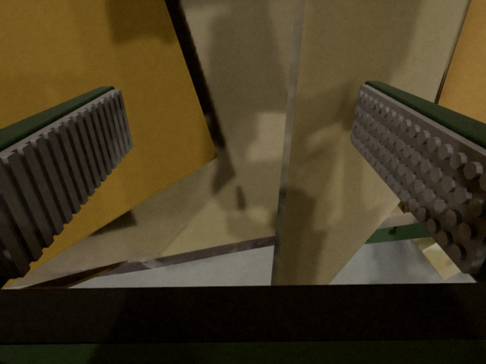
fingertip distance (the spot at pixel x=240, y=77) (millimetres): 261
the spot at pixel x=126, y=181 vs the spot at pixel x=276, y=54 nearest fingers: spot at pixel x=126, y=181
